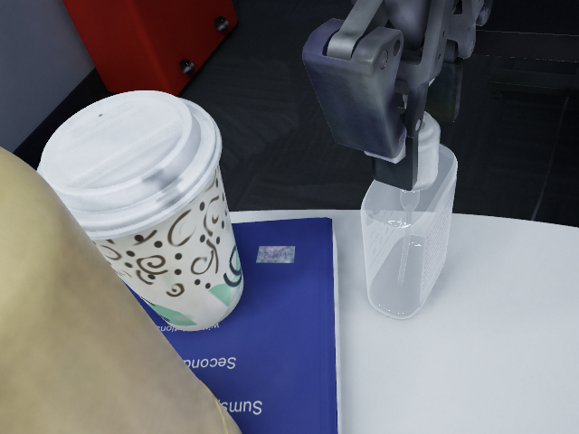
Q1. How far is it from pixel (23, 380) over to the hand sanitizer pump bottle at (393, 222)?
A1. roughly 201 millimeters

Q2. How far is it from pixel (380, 2) over to pixel (141, 269)?
A2. roughly 164 millimeters

Q3. How far is it from pixel (288, 161) over to pixel (35, 295)?
A3. roughly 1439 millimeters

